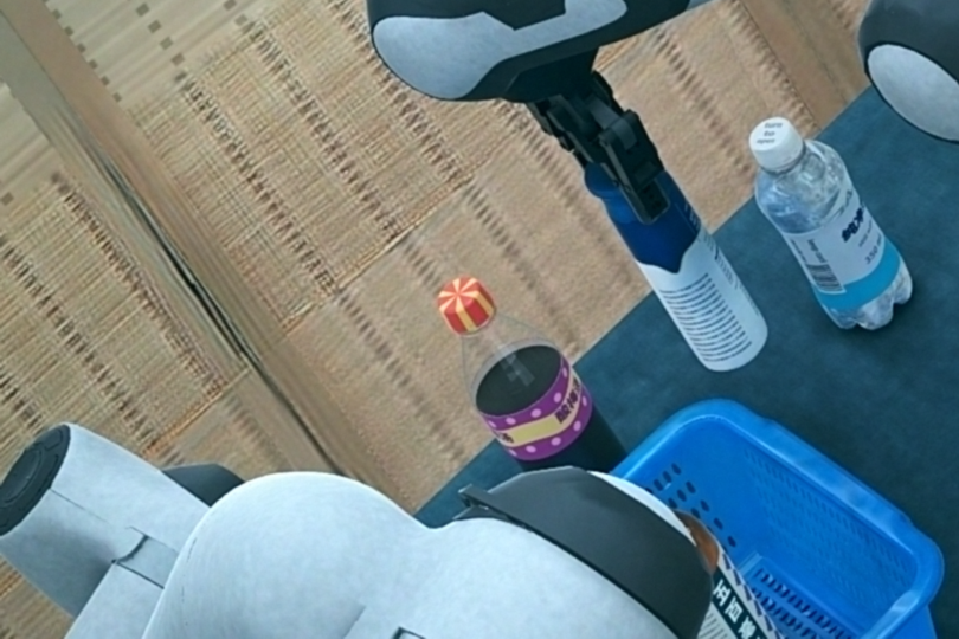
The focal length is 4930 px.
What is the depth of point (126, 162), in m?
3.74
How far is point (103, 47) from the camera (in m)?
3.69
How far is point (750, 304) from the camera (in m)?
3.10
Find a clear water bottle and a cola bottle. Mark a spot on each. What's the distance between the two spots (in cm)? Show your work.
Clear water bottle: pixel (836, 273), depth ≈ 315.3 cm
Cola bottle: pixel (533, 386), depth ≈ 303.4 cm
Gap across the image ≈ 20.4 cm
Depth gap = 315.3 − 303.4 = 11.9 cm
Total distance = √(gap across the image² + depth gap²) = √(20.4² + 11.9²) = 23.6 cm
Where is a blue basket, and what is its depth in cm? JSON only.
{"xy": [843, 557], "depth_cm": 299.5}
